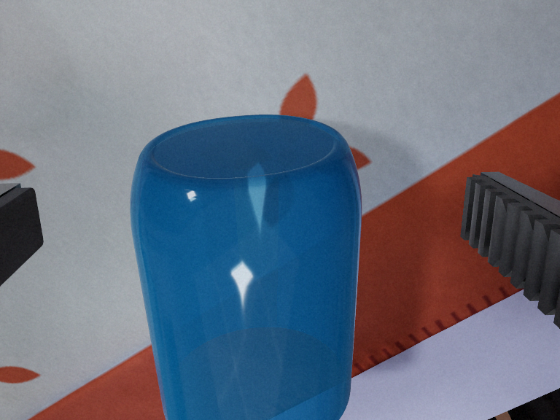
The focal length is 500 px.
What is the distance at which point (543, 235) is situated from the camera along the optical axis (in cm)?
7.0

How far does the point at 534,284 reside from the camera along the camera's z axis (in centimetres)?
7.3

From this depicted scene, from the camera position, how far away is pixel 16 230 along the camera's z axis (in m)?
0.09

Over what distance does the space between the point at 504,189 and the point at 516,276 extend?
16 mm

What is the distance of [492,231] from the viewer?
8.5 centimetres

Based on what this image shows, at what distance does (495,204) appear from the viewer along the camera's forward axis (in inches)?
3.28

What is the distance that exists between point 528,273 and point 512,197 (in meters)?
0.01

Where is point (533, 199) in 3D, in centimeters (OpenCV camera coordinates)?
(4.0, -0.2, 8.0)

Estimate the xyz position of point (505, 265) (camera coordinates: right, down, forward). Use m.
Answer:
(0.036, 0.009, 0.080)

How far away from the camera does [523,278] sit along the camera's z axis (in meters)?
0.08

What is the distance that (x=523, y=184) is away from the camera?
8.8 centimetres

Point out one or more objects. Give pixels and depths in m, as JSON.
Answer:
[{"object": "blue plastic cup", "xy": [226, 348], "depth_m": 0.142}]

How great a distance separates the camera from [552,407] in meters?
0.57

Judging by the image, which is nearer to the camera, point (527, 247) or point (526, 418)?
point (527, 247)

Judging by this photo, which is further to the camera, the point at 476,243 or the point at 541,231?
the point at 476,243

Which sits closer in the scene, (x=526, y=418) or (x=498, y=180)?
(x=498, y=180)
